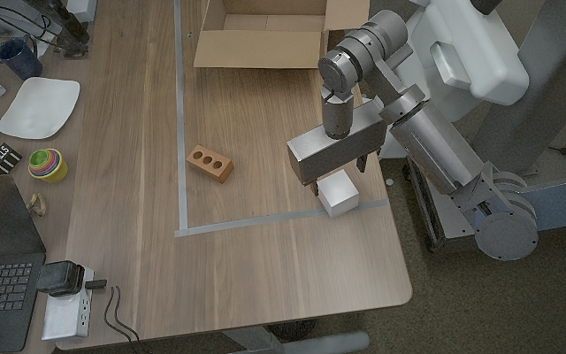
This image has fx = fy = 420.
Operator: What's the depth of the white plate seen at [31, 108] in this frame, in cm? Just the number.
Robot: 123.5
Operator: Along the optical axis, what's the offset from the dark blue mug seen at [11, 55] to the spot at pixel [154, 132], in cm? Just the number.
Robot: -18.5
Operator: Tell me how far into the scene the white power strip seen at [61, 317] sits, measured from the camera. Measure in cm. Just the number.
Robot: 83.5
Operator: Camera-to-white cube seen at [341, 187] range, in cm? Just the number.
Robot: 87.7
